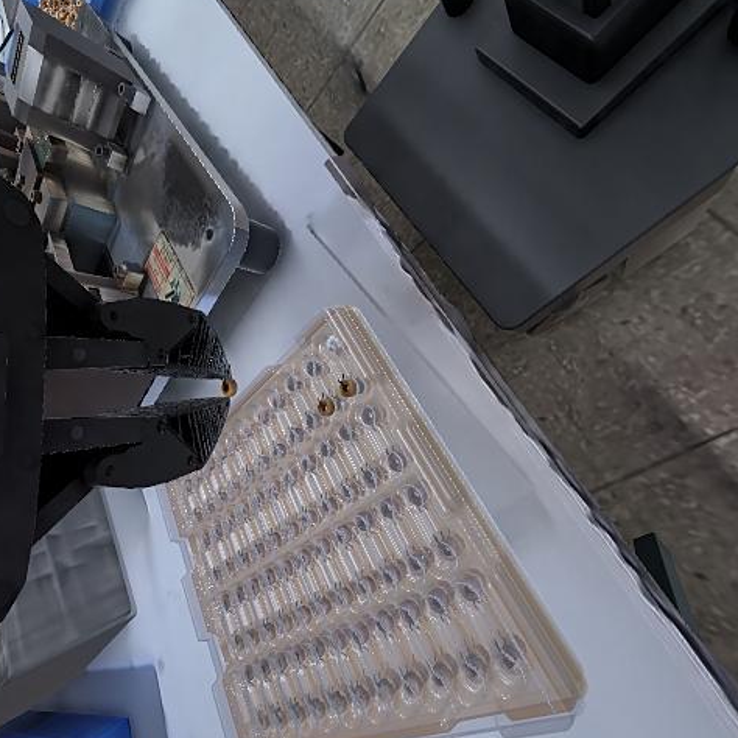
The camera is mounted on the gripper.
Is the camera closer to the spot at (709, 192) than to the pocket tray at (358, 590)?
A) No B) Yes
A
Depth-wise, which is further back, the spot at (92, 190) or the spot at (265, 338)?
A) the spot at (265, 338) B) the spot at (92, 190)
B
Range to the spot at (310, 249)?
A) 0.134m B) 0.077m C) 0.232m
C
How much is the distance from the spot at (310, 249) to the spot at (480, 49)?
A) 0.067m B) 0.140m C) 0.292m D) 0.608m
D
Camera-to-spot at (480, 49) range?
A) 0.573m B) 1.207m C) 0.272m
A
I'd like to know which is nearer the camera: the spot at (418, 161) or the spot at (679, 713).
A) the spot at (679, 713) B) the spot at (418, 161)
A
